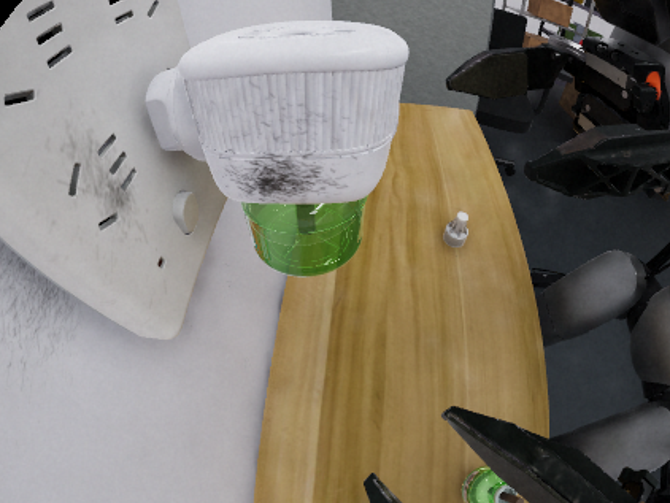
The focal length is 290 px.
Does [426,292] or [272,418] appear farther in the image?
[426,292]

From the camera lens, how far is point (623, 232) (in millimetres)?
1085

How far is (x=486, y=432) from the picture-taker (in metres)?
0.057

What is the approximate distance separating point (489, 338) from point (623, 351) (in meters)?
1.218

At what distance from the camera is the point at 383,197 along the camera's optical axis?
385 mm

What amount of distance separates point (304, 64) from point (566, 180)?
0.304 feet

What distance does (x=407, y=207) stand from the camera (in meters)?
0.372

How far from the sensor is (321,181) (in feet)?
0.223

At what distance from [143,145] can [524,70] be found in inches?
7.16

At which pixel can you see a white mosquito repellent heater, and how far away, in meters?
[281,89], 0.049 meters

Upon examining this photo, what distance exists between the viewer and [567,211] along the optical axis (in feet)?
3.888

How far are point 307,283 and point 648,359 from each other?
0.454 metres

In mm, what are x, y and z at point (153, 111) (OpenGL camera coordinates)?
(-52, 40, -66)

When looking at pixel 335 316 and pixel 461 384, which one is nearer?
pixel 461 384

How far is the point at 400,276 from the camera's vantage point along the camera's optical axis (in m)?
0.316

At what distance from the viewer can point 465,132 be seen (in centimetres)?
46.7

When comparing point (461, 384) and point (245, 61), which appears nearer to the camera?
point (245, 61)

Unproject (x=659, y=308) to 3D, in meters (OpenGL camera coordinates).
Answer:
(0.400, -0.059, -0.192)
